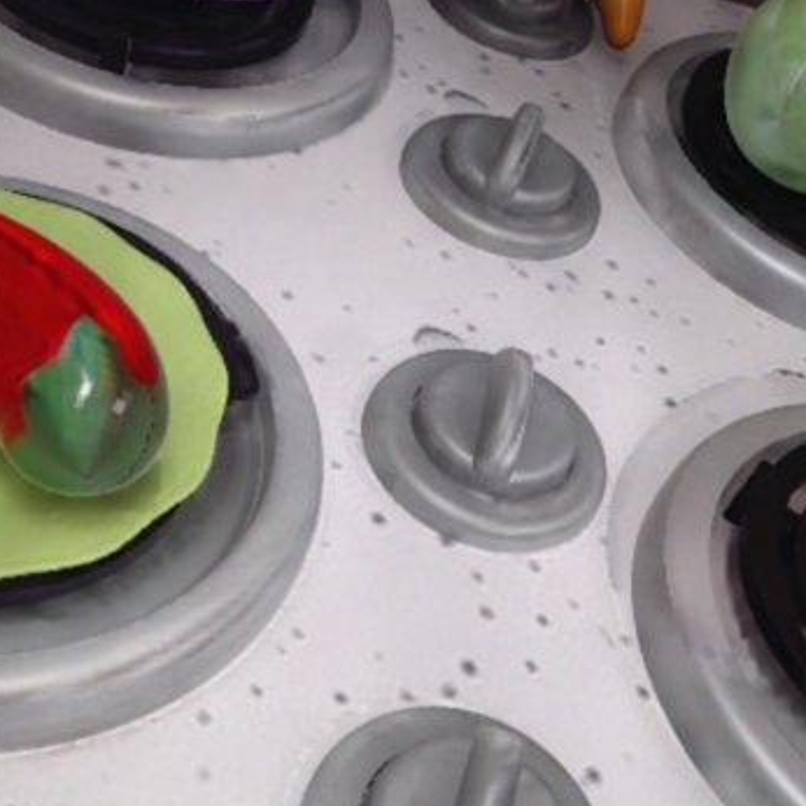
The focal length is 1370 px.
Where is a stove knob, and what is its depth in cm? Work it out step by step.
Pixel: (492, 401)
Endpoints: (449, 363), (541, 495)
Span in pixels = sqrt((541 - 449)^2 + (495 - 363)^2) = 161 px
Actual span: about 3.5 cm
Distance from the camera = focal length * actual span / span in pixels = 1370 * 3.5 / 161 = 29.8 cm
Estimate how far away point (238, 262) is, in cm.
31.6
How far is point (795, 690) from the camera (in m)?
0.270
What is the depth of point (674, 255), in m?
0.364
